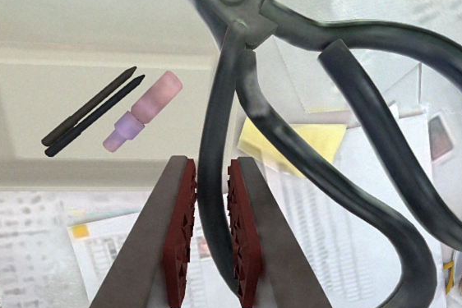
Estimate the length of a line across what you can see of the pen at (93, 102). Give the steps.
Real span ≈ 14.1 cm
Edges: (43, 144), (136, 67)
Apparent span = √((136 - 43)² + (144 - 67)²) = 121 px
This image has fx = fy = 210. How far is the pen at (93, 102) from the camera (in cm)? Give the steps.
Depth = focal length · real span / apparent span = 210 · 14.1 / 121 = 24.5 cm
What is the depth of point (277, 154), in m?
0.273
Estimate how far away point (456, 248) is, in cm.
7.5
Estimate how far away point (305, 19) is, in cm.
8.2
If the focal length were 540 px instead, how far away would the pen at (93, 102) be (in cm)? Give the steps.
Depth = focal length · real span / apparent span = 540 · 14.1 / 121 = 62.9 cm
